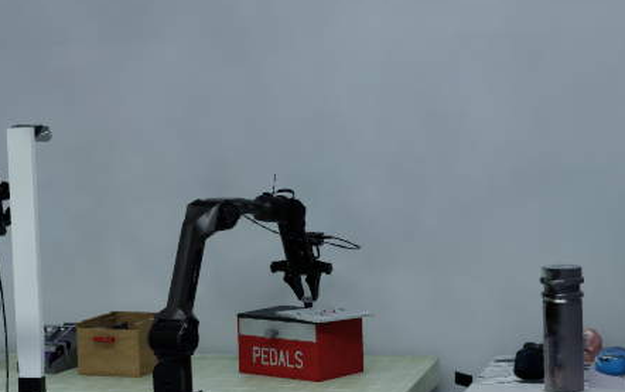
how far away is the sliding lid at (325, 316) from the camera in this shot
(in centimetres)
433
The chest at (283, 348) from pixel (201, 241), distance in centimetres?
40
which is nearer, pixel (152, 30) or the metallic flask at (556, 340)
metallic flask at (556, 340)
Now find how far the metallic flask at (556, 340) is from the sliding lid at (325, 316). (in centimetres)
54
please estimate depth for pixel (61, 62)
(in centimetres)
476
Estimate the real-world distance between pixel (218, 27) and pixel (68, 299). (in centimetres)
77
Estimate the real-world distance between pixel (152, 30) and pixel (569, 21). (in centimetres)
99
